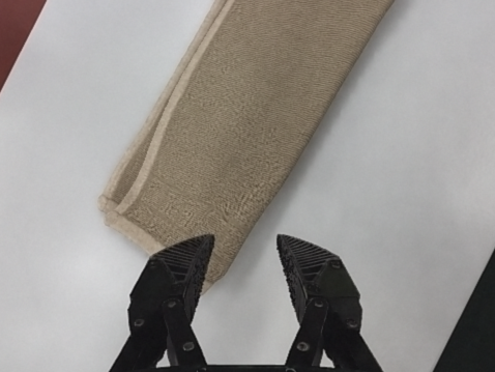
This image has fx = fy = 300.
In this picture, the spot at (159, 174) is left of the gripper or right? left
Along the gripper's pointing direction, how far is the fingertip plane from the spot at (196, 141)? 10.4 cm
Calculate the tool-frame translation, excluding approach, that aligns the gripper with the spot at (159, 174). left by 8.8 cm, up by 2.0 cm
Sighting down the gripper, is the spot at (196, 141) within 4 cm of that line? no
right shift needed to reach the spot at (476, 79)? yes
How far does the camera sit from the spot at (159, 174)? 30.8 cm
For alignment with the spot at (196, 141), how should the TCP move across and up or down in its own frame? left by 4.9 cm, up by 5.4 cm
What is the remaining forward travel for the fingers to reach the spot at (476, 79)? 6.0 cm
